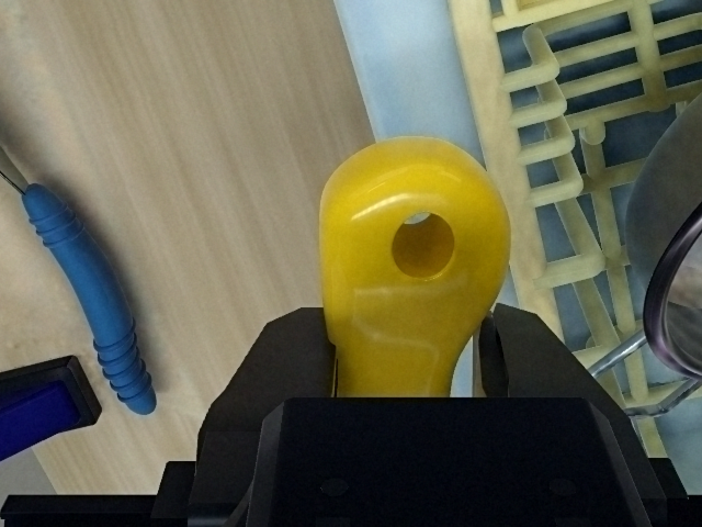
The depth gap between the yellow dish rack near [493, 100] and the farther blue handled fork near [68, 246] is 3.8 inches.
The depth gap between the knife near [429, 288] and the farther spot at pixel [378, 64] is 2.6 inches.
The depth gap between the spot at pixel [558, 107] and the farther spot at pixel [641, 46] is 1.3 inches.
